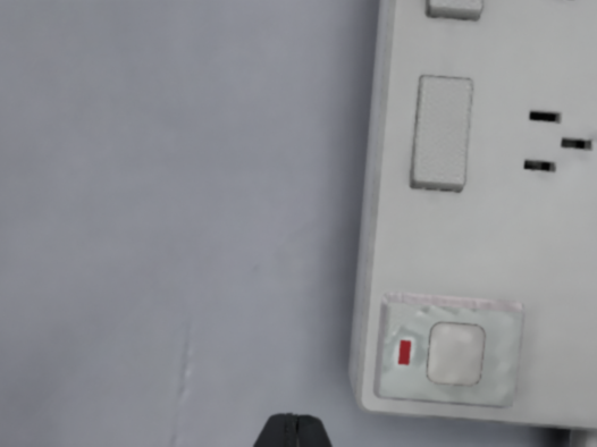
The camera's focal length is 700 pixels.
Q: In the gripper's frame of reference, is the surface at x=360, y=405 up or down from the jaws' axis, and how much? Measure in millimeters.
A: The gripper's vertical error to the surface at x=360, y=405, expressed in its own frame, is 58 mm down.
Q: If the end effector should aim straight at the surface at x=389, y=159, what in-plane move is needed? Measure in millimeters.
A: You'd go 25 mm to the right and 5 mm up.
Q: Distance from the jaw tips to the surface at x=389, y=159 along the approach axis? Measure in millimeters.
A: Approx. 98 mm.
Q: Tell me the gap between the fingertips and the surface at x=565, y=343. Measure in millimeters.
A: It measures 115 mm.
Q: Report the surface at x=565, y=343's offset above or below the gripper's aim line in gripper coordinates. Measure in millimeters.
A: For the arm to point straight at the surface at x=565, y=343, its up/down shift in the gripper's own frame is 40 mm down.
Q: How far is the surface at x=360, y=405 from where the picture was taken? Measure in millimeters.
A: The camera is 190 mm from the surface at x=360, y=405.
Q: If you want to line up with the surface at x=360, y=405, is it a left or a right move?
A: It's right for the surface at x=360, y=405.
